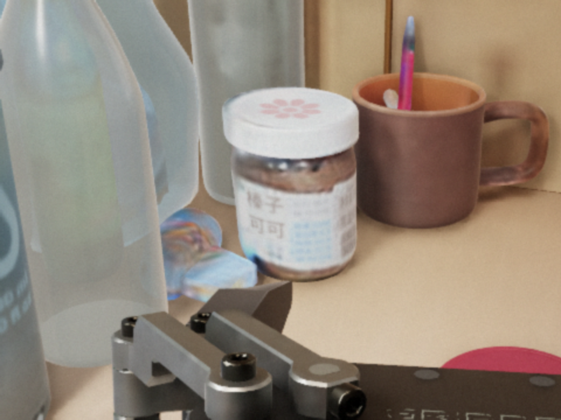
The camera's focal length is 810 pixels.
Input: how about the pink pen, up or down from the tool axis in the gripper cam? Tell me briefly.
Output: Up, in its own frame.
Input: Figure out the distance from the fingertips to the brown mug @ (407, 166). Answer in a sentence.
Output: The fingertips are 324 millimetres from the brown mug.
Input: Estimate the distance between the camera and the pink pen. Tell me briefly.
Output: 599 millimetres or so.
